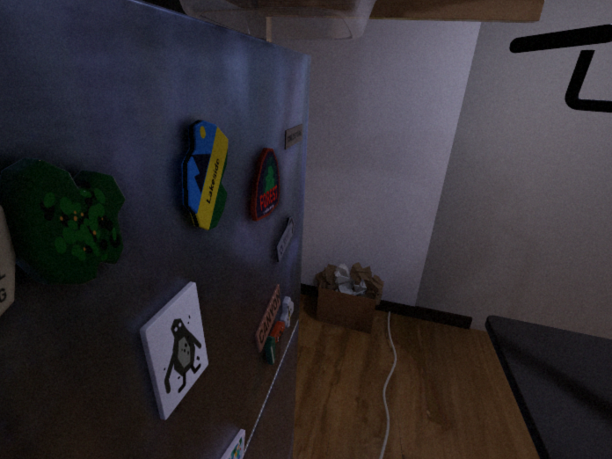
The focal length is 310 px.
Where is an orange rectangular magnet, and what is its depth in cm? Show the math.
Position in the image: (271, 307)
Edges: (257, 345), (279, 289)
Size in pixels = sqrt((279 - 257)^2 + (345 - 289)^2) = 60 px
Real size: about 8.6 cm
Distance from the camera = focal length * real size / size in pixels = 310 * 8.6 / 60 = 44.4 cm
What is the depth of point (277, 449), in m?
0.63
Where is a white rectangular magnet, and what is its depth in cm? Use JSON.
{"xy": [179, 338], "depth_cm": 21.7}
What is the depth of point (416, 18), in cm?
46.2
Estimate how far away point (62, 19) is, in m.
0.12
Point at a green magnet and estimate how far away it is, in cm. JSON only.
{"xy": [26, 222], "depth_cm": 10.5}
